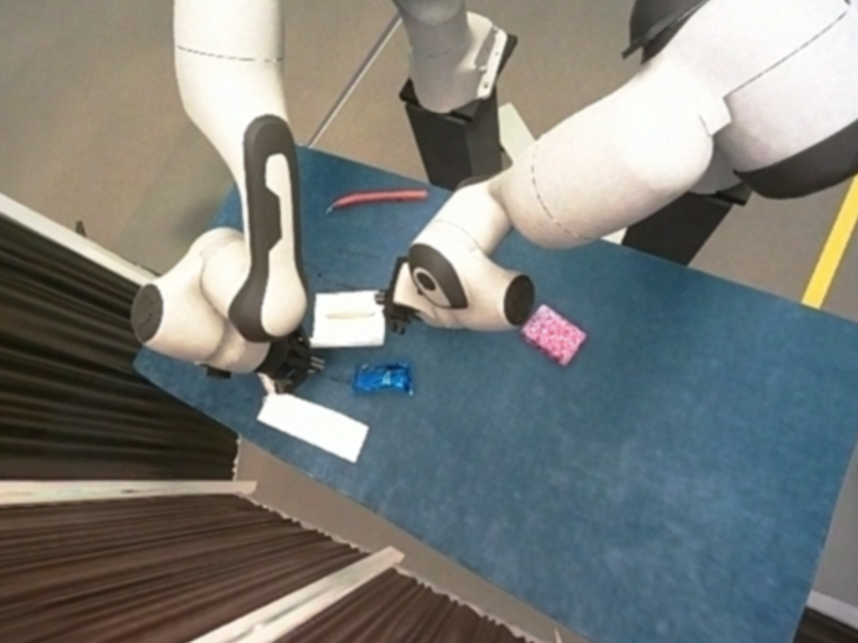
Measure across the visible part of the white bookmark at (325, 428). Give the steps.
True size ~ 21.1 cm
Edges: (263, 397), (361, 446)
Apparent size = sqrt((361 - 263)**2 + (446 - 397)**2) = 110 px
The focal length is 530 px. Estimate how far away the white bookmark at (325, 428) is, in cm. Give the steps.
Depth = focal length * true size / apparent size = 530 * 21.1 / 110 = 101.7 cm
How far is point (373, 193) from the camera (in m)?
1.083
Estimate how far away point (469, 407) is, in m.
0.908
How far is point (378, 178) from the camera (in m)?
1.091
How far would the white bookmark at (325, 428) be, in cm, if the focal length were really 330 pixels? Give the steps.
Depth = focal length * true size / apparent size = 330 * 21.1 / 110 = 63.3 cm
